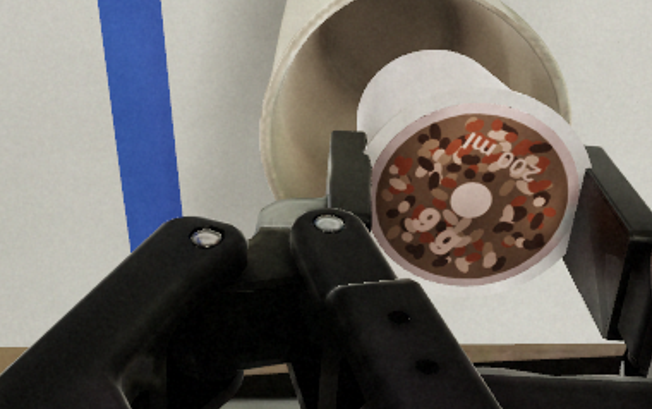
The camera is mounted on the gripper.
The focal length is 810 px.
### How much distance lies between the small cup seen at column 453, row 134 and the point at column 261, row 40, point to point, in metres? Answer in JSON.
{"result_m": 0.167}

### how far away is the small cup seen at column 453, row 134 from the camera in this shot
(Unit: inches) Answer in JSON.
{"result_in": 6.0}

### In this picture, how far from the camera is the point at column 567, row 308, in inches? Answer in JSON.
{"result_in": 14.1}

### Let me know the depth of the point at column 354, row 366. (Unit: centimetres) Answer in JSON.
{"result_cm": 9.7}

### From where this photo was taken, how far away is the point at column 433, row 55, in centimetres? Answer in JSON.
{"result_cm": 18.5}

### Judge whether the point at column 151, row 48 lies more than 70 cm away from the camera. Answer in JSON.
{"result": false}

